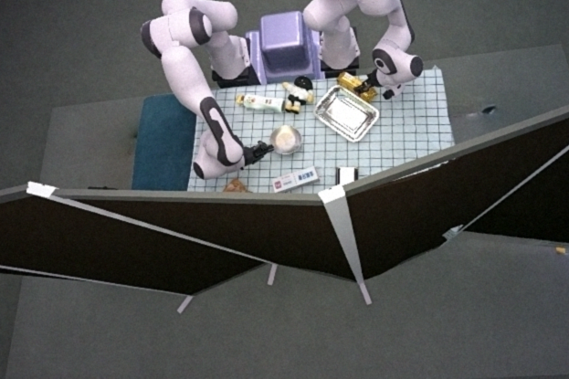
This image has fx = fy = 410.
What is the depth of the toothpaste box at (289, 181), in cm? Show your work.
True size ≈ 18.3 cm
Edges: (274, 187), (317, 173)
Apparent size = √((317 − 274)² + (187 − 173)²) = 45 px
Distance = focal length × true size ÷ apparent size = 410 × 18.3 ÷ 45 = 166.7 cm
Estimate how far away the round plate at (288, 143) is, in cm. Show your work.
True size ≈ 13.2 cm
Edges: (269, 139), (301, 139)
Apparent size = 301 − 269 = 32 px
Distance = focal length × true size ÷ apparent size = 410 × 13.2 ÷ 32 = 169.1 cm
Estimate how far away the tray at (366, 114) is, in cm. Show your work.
True size ≈ 24.8 cm
Edges: (322, 96), (368, 129)
Apparent size = √((368 − 322)² + (129 − 96)²) = 57 px
Distance = focal length × true size ÷ apparent size = 410 × 24.8 ÷ 57 = 178.4 cm
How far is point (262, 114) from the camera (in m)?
1.785
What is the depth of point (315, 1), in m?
1.452
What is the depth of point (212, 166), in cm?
142.9
